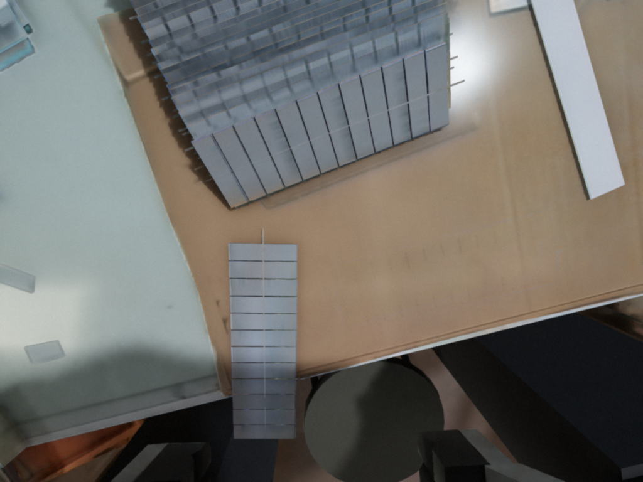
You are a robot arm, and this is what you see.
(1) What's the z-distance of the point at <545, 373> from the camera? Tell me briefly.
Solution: It's about 31.3 cm away.
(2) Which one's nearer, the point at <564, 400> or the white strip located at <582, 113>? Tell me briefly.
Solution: The white strip located at <582, 113>, I think.
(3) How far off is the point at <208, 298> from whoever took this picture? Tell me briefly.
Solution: Estimated at 18.0 cm.
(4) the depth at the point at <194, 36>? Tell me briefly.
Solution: The camera is 13.4 cm from the point at <194, 36>.
